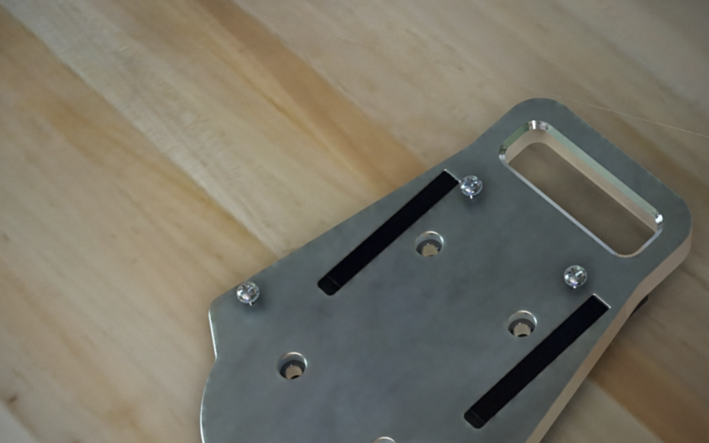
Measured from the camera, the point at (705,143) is 1.211 m away.
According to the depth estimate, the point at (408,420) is 1.093 m from the camera.
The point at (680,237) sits 1.127 m from the camera.
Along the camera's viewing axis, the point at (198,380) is 1.147 m out.
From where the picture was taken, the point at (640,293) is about 1.125 m away.
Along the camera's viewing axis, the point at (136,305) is 1.175 m out.
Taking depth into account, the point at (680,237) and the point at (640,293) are 0.036 m apart.
